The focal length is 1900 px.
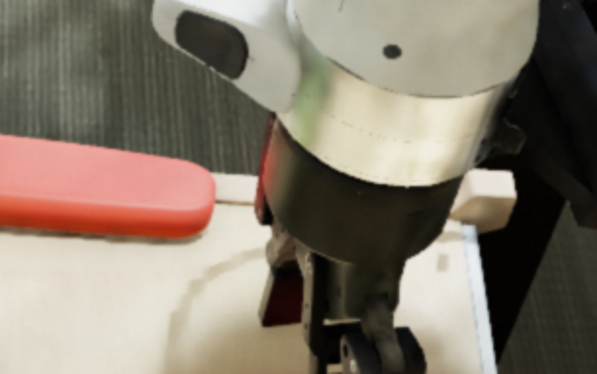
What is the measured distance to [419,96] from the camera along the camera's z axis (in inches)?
24.99

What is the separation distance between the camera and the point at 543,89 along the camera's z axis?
2.349 feet

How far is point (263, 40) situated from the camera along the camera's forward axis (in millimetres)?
661

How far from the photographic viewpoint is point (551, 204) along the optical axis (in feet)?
4.012

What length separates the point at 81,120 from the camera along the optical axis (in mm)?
1918

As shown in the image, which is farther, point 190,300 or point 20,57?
point 20,57

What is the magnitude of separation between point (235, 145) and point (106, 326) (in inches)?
41.34

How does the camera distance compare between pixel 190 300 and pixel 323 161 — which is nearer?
pixel 323 161

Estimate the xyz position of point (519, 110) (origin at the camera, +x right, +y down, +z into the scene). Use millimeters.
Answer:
(82, -28, 705)

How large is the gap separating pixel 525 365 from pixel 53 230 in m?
0.966

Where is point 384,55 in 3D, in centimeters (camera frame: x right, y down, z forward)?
(2.8, -4.3, 62.7)

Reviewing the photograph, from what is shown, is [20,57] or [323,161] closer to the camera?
[323,161]

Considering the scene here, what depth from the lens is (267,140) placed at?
0.800m

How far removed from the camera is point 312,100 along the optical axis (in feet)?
2.155

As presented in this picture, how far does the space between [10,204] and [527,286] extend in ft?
1.583

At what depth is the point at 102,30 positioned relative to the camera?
200.9 centimetres

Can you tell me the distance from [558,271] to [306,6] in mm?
1288
